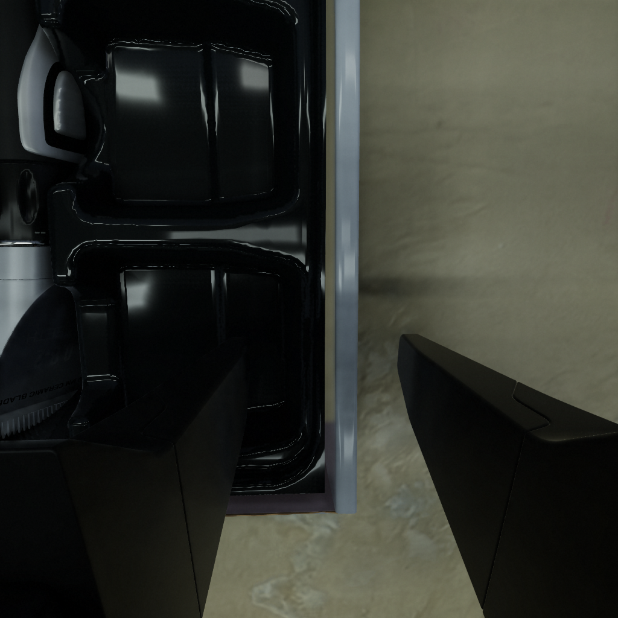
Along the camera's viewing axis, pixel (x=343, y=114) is 100 millimetres out.
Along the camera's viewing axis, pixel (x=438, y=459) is 87 millimetres out.
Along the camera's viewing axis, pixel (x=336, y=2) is 98 millimetres out.
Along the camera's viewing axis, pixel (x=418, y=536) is 181 millimetres out.
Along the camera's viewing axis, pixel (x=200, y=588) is 71 millimetres out.
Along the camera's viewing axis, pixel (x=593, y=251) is 168 millimetres out.
